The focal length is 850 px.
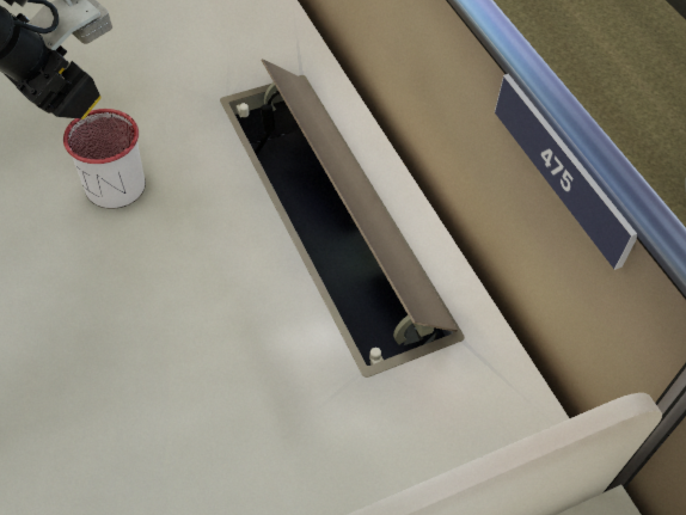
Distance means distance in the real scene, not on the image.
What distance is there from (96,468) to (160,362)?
0.463 feet

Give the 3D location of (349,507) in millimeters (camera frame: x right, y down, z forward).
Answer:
(7, 263, 888)

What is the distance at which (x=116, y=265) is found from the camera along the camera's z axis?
1.060 metres

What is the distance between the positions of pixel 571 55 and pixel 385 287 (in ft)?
5.452

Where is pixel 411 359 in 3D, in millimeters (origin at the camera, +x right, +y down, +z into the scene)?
(81, 119, 994)

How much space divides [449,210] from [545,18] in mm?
1751

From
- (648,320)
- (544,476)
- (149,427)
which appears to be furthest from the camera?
(149,427)

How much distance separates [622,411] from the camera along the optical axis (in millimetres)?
718

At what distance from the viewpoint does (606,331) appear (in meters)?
0.872

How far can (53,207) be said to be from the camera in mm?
1111

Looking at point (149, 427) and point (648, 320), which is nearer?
point (648, 320)

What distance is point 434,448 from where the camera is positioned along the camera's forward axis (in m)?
0.931

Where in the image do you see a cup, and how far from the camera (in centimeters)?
(92,148), 111.8 centimeters

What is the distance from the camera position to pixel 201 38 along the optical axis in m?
1.315

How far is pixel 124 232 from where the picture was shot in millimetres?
1091

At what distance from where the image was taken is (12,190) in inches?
44.30

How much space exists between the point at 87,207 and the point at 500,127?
1.775 ft

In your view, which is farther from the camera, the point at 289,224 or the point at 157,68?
the point at 157,68
